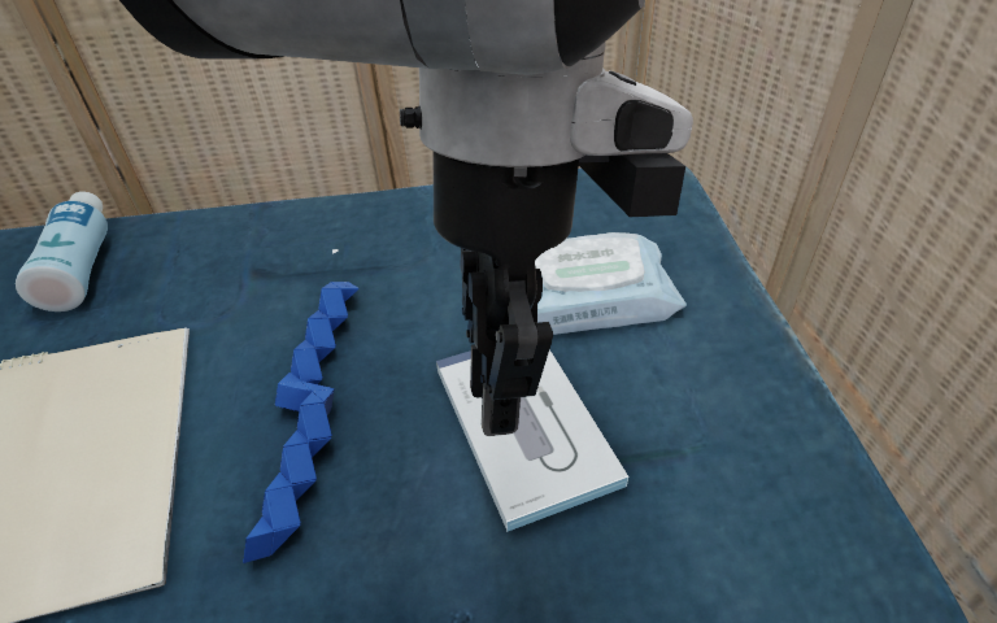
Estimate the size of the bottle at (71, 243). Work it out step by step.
Physical span ≈ 14.2 cm
Edge pixels: (39, 308), (91, 205)
Apparent span = √((91 - 39)² + (308 - 205)²) = 115 px
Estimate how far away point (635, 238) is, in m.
0.775
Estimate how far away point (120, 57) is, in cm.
111.2
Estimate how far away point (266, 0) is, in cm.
20.3
